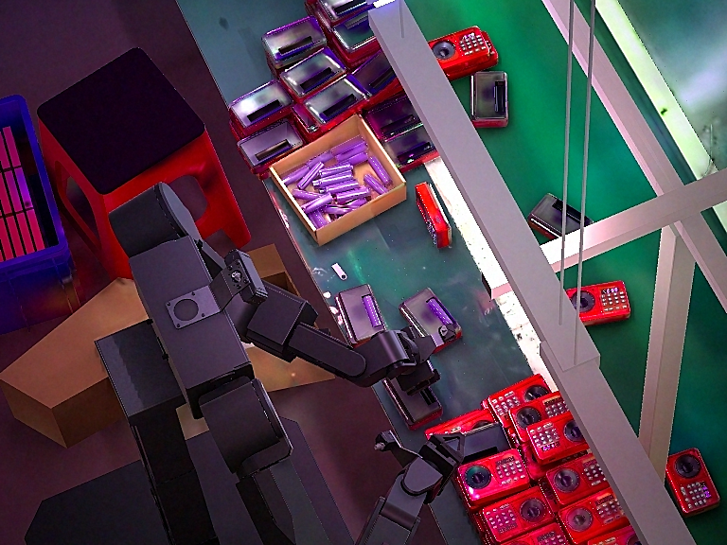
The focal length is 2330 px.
Say how much deeper pixel column 69, row 76 sits than pixel column 488, row 410. Say it as you would aloud.
One hundred thirty-six centimetres.
Which one is closer up, pixel column 693, row 447 or pixel column 212, row 214?
Pixel column 693, row 447.
What is the Euclidean distance between pixel column 693, row 447 and the radio near column 279, row 53? Say it as you would aloud.
One hundred ten centimetres.
Pixel column 646, row 395 or the radio near column 279, row 53, which one's closer?
Pixel column 646, row 395.
Could you estimate how much farther pixel column 50, row 234 is from the camera than pixel column 623, row 114? Say it as you would aloud.
Two hundred eighteen centimetres.
